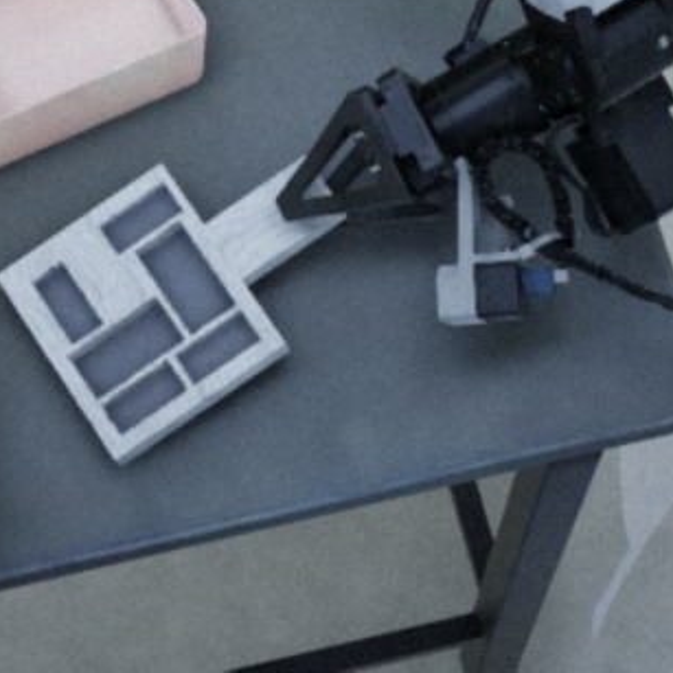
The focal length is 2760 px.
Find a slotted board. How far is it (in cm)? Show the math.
Location: (152, 316)
Endpoints: (127, 186), (255, 374)
Apparent span = √((255 − 127)² + (374 − 186)²) = 227 px
Real span ≈ 13.5 cm
Depth = focal length × real span ÷ apparent span = 2760 × 13.5 ÷ 227 = 164.1 cm
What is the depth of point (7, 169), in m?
1.641
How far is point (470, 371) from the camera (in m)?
1.584
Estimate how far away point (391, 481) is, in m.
1.558
